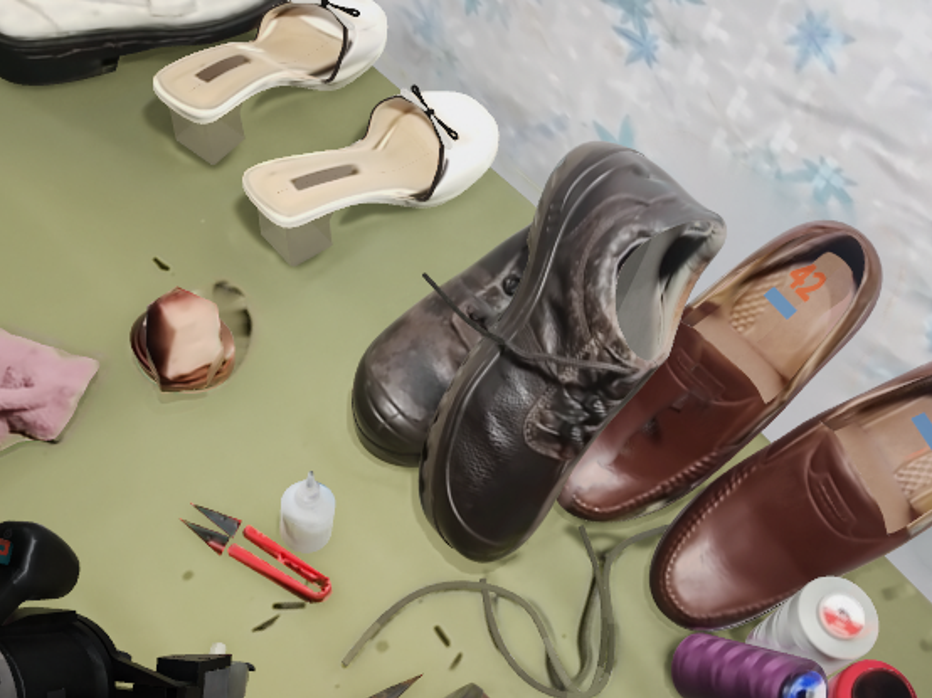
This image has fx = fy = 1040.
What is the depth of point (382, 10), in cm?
94.4
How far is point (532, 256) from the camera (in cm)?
69.0
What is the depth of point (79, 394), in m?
0.729
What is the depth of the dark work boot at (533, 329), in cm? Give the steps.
True span ~ 26.0 cm
Edges: (418, 482), (658, 166)
Span in pixels = sqrt((658 - 418)**2 + (482 - 166)**2) = 397 px
Distance from the camera = focal length * true span / span in pixels = 1040 * 26.0 / 397 = 68.1 cm
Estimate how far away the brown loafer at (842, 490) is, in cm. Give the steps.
True span ~ 10.1 cm
Edges: (807, 420), (877, 560)
Span in pixels = sqrt((877 - 807)**2 + (560 - 420)**2) = 157 px
Distance from the camera = focal length * true span / span in pixels = 1040 * 10.1 / 157 = 66.9 cm
